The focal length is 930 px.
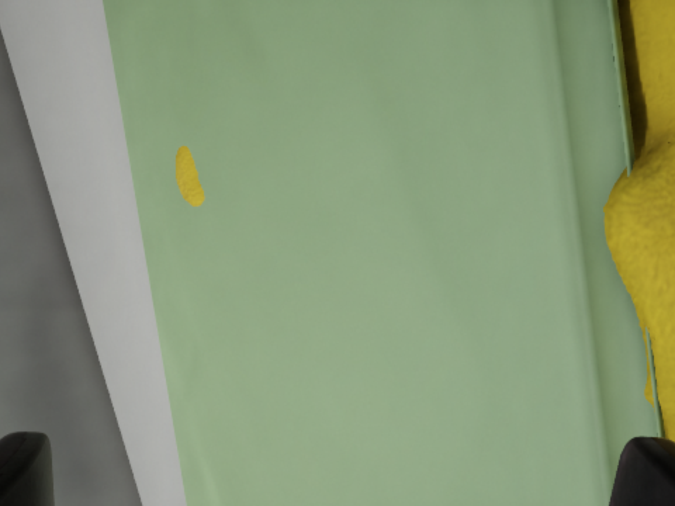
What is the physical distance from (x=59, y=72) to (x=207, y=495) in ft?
0.789

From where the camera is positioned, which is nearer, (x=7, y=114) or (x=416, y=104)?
(x=416, y=104)

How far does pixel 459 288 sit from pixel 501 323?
0.017 meters

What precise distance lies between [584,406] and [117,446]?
368mm

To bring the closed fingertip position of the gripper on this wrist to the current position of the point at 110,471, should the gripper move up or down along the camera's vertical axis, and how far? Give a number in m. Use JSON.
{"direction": "down", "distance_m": 0.094}

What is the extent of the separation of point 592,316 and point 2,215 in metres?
0.412

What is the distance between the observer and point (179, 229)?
0.386 m

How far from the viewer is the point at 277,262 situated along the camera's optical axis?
32.8 centimetres

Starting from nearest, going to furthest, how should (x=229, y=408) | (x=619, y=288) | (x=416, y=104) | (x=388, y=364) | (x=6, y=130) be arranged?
(x=619, y=288) < (x=416, y=104) < (x=388, y=364) < (x=229, y=408) < (x=6, y=130)

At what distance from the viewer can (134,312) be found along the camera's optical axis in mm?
477

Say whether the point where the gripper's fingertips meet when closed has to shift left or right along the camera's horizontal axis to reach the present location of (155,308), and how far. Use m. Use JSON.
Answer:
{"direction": "left", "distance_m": 0.082}

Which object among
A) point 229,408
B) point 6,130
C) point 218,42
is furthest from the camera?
point 6,130

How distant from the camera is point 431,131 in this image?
25.2cm

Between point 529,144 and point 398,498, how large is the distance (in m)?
0.127

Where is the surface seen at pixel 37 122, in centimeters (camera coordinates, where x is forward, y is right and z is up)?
(53.5, -17.4, 7.5)

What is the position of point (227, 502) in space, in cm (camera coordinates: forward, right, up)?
(39.5, -4.7, -10.6)

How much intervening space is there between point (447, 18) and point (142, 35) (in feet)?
0.592

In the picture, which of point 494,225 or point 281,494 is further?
point 281,494

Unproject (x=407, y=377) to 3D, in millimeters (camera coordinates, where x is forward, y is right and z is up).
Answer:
(280, 21, -37)

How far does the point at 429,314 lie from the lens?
0.874ft

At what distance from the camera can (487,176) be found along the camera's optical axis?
9.40 inches

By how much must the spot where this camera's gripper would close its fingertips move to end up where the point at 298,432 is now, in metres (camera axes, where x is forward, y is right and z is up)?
(0.220, -0.014, -0.034)

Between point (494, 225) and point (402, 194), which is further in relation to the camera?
point (402, 194)

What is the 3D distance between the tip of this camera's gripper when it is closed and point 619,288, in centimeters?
12.7

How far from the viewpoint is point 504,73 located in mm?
228

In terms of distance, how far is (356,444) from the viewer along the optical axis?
30.8 cm

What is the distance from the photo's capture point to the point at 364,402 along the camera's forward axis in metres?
0.300
